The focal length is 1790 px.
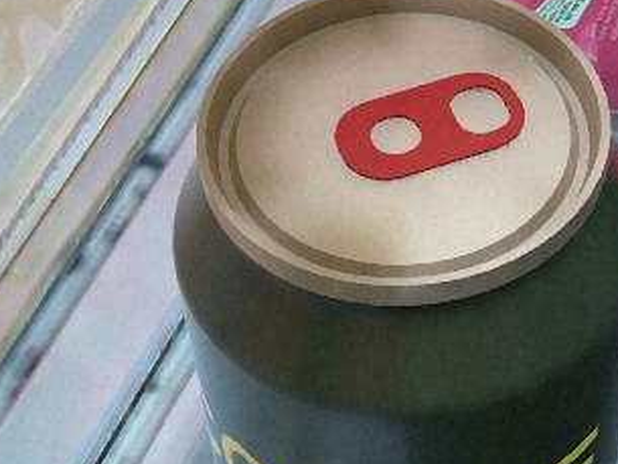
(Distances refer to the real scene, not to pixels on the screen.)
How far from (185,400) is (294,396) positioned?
0.413 ft

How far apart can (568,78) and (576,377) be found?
40 mm

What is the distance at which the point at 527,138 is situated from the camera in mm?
233

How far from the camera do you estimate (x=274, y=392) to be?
0.233 meters

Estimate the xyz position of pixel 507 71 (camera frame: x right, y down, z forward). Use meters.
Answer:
(0.027, -0.021, 0.241)

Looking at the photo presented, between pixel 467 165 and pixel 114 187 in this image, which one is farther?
pixel 114 187

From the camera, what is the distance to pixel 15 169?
1.354 feet

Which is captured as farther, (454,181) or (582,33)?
(582,33)

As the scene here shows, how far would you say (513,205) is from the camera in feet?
0.741

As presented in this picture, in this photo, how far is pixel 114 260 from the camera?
14.90 inches

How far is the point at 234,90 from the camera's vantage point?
243 mm

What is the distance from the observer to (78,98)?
0.426 m

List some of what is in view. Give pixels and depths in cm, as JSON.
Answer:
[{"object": "can", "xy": [428, 185], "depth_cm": 22.8}]

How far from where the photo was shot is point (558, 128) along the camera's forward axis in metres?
0.234

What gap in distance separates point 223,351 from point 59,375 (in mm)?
130

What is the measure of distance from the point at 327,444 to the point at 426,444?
0.014 metres

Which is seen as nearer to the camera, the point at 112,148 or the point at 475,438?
the point at 475,438

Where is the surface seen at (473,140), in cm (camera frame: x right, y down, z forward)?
(2.1, -1.2, 23.2)
